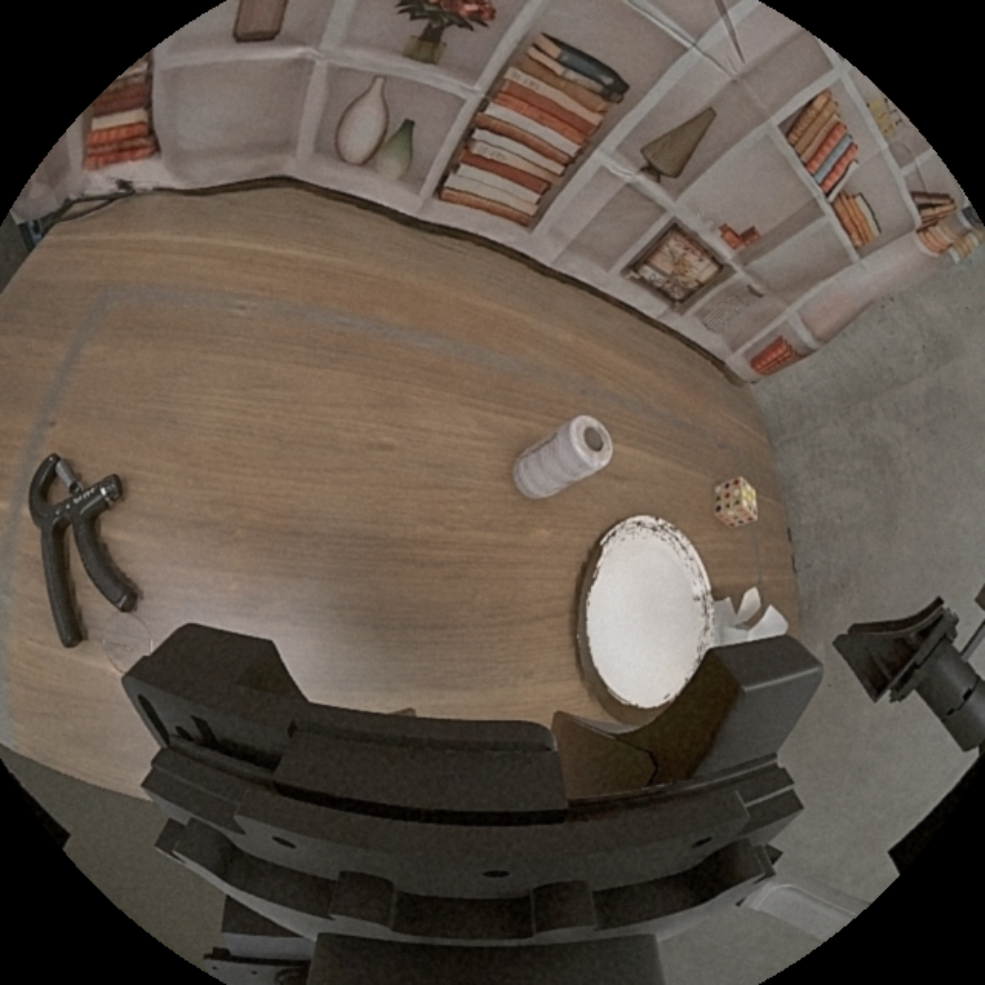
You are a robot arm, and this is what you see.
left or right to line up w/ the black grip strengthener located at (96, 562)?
left

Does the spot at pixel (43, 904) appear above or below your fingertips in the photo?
below

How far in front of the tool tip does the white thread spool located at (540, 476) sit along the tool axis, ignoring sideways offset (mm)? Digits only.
233

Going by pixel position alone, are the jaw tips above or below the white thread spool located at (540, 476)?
below

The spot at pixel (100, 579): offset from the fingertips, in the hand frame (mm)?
279 to the left, 21 up, 40 forward

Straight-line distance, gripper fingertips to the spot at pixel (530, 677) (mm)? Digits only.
214

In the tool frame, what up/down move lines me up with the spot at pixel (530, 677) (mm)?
133 down

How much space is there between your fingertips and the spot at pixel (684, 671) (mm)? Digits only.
411

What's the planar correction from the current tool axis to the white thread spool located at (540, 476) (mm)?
49 to the right, 45 up

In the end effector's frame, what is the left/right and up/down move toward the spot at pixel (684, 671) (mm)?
258 to the right, 218 down

